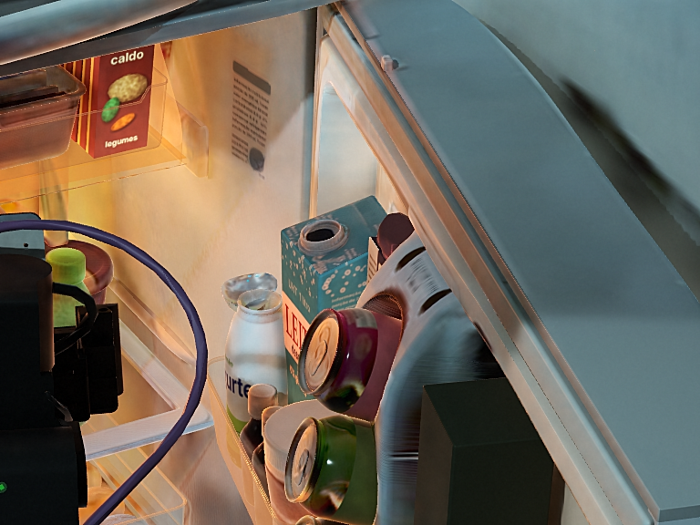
- For this image, is point x=410, y=338 less than 0.8m away from the camera?
A. No
B. Yes
- A
- Which one is less deep in the scene, point x=46, y=324 or the clear bin at pixel x=107, y=126?
A. point x=46, y=324
B. the clear bin at pixel x=107, y=126
- A
- What's the camera's distance to point x=78, y=16?
A. 2.36m
B. 1.61m
- B
- is point x=280, y=325 nearer to camera compared to point x=566, y=260
A. Yes
B. No
- B
- Distance of point x=365, y=291 from the lens?
A. 1.61m
B. 0.79m
C. 1.13m
- A
- How far away from the viewer does point x=77, y=440 sit?
A. 1.44m
B. 2.42m
- A
- What's the 3D distance point x=365, y=291 to the clear bin at pixel x=107, y=126?
A. 0.10m
B. 0.44m
C. 0.27m
D. 0.17m
- B
